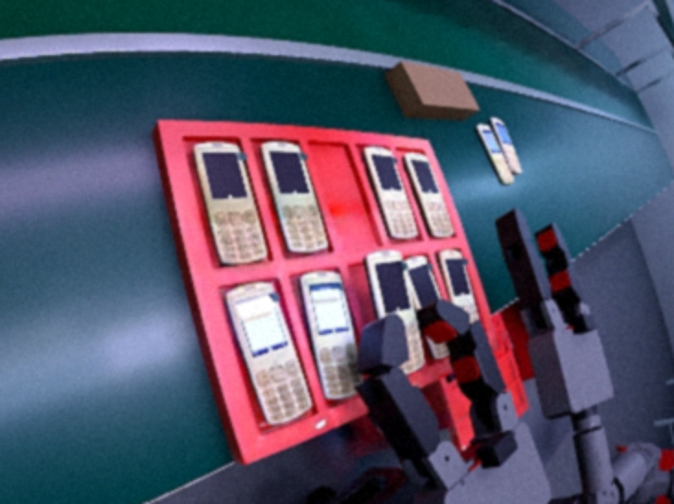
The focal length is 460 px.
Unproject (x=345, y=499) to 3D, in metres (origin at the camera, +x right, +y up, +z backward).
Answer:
(0.029, -0.590, -0.994)

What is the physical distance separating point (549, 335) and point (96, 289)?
529 mm

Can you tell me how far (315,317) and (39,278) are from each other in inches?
10.61

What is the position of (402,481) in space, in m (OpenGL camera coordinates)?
(0.159, -0.526, -0.968)

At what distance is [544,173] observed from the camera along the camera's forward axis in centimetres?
106.3

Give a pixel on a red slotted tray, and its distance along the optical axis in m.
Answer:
[360,229], 0.570 m

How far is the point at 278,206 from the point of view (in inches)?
19.17

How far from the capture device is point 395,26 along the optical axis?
86.7cm

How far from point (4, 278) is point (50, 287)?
0.042 meters

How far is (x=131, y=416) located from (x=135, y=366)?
4.4 cm

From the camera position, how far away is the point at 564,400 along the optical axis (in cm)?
51.7

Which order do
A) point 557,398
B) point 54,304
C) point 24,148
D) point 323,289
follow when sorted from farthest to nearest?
1. point 557,398
2. point 323,289
3. point 24,148
4. point 54,304

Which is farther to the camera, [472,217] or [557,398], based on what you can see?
[472,217]

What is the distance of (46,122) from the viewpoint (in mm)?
378

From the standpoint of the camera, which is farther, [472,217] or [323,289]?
[472,217]

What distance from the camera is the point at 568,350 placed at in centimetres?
55.7

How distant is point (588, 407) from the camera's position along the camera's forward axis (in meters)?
0.537

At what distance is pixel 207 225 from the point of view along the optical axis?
17.36 inches
